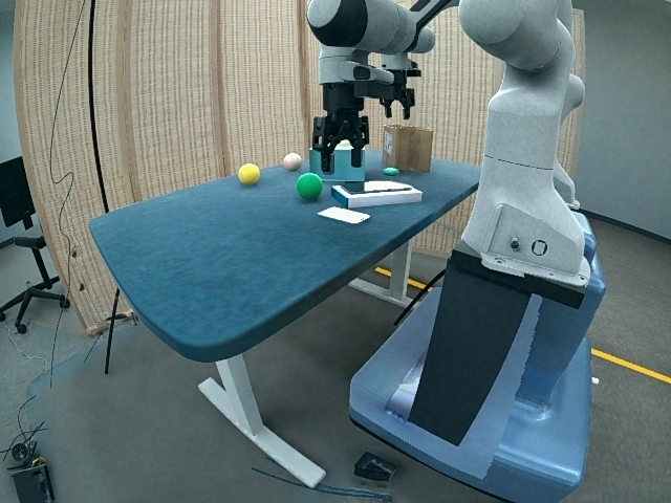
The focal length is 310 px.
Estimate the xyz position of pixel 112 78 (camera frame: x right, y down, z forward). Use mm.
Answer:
(-979, -762, 942)

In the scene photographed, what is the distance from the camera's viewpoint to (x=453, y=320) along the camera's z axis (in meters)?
0.47

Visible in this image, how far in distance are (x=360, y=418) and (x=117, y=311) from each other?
1.35 metres

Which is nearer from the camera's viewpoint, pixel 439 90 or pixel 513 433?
pixel 513 433

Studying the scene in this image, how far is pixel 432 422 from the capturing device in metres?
0.59

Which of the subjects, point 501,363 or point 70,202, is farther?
point 70,202

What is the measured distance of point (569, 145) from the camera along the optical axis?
1.28 metres

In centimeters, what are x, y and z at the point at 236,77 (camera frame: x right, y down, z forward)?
(-50.7, -89.4, 133.8)

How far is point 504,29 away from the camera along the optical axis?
238 mm

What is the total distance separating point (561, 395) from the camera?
24.86 inches

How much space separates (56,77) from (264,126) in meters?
1.11

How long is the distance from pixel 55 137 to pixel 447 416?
1678mm

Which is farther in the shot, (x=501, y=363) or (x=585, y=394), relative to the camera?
(x=585, y=394)

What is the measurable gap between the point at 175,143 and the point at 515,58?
1.43 meters

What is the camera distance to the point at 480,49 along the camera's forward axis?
133.6 centimetres

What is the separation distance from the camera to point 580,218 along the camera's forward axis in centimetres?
55.3

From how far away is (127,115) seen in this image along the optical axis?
3.476ft
